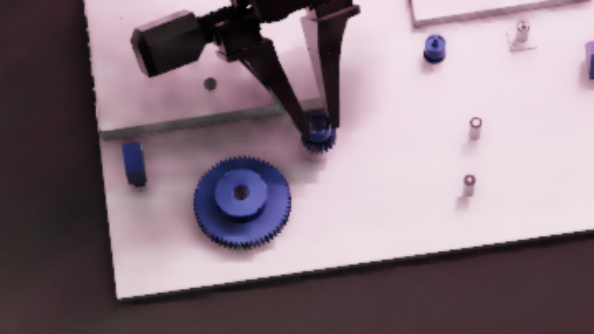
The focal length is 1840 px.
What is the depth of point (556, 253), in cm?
115.3
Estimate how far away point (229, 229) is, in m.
1.164
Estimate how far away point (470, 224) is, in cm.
115.9
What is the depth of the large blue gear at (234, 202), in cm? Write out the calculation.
Actual size ≈ 6.2 cm
Edges: (194, 202), (290, 202)
Apparent size = 290 - 194 = 96 px
Depth = focal length * actual size / apparent size = 1840 * 6.2 / 96 = 118.8 cm
